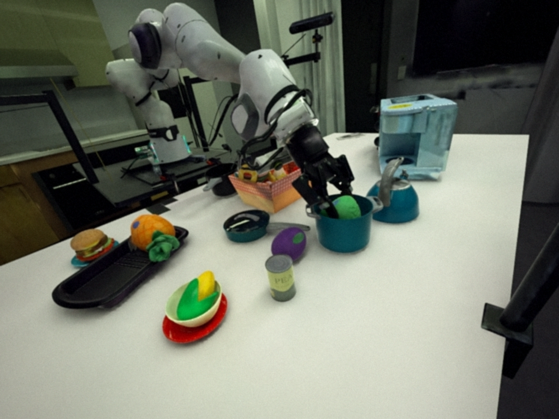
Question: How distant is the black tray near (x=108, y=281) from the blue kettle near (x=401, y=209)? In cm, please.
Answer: ~63.0 centimeters

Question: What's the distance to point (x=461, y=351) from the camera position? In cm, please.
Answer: ~27.4 centimeters

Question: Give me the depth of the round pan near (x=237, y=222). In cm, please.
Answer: ~55.3 centimeters

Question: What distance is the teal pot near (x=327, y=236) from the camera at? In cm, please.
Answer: ~44.8 centimeters

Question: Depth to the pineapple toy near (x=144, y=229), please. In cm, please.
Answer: ~50.0 centimeters

